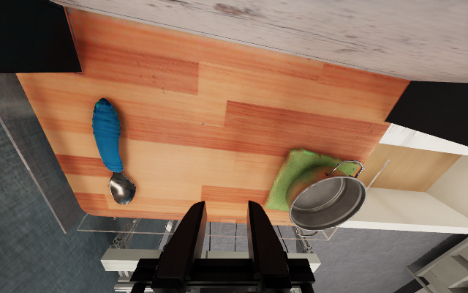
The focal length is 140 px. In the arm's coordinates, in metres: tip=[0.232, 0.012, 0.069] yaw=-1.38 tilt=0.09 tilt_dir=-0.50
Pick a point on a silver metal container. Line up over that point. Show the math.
Silver metal container: at (311, 206)
Spot straight below the gripper: (226, 160)
Offset right in the picture ≈ 0.134 m
Offset up in the picture ≈ -0.088 m
Picture right, in the arm's axes = (cos(yaw), sin(yaw)) = (cos(-1.38), sin(-1.38)) = (0.190, -0.982)
Picture up, in the arm's axes = (-sin(yaw), cos(yaw)) = (0.982, 0.190)
Move = offset right * picture right + offset up * picture up = 0.134 * (0.190, -0.982) + (-0.088) * (0.982, 0.190) = (-0.061, -0.148) m
New position = tip + move = (0.232, 0.012) + (-0.061, -0.148) = (0.171, -0.136) m
Length of the move = sqrt((-0.061)^2 + (-0.148)^2) = 0.160 m
Lined up to begin with (within 0.02 m)? 0.160 >= 0.02, so no
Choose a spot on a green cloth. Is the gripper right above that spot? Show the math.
Green cloth: at (294, 165)
Spot straight below the gripper: (226, 160)
Offset right in the picture ≈ 0.089 m
Offset up in the picture ≈ -0.006 m
Picture right, in the arm's axes = (cos(yaw), sin(yaw)) = (cos(-1.38), sin(-1.38)) = (0.190, -0.982)
Picture up, in the arm's axes = (-sin(yaw), cos(yaw)) = (0.982, 0.190)
Move = offset right * picture right + offset up * picture up = 0.089 * (0.190, -0.982) + (-0.006) * (0.982, 0.190) = (0.011, -0.089) m
New position = tip + move = (0.232, 0.012) + (0.011, -0.089) = (0.243, -0.077) m
Length of the move = sqrt(0.011^2 + (-0.089)^2) = 0.090 m
Lined up (within 0.02 m)? 0.090 >= 0.02, so no
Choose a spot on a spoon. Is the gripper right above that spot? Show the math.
Spoon: at (108, 132)
Spot straight below the gripper: (226, 160)
Offset right in the picture ≈ -0.119 m
Offset up in the picture ≈ 0.047 m
Picture right, in the arm's axes = (cos(yaw), sin(yaw)) = (cos(-1.38), sin(-1.38)) = (0.190, -0.982)
Picture up, in the arm's axes = (-sin(yaw), cos(yaw)) = (0.982, 0.190)
Move = offset right * picture right + offset up * picture up = -0.119 * (0.190, -0.982) + 0.047 * (0.982, 0.190) = (0.024, 0.126) m
New position = tip + move = (0.232, 0.012) + (0.024, 0.126) = (0.256, 0.138) m
Length of the move = sqrt(0.024^2 + 0.126^2) = 0.128 m
Lined up (within 0.02 m)? 0.128 >= 0.02, so no
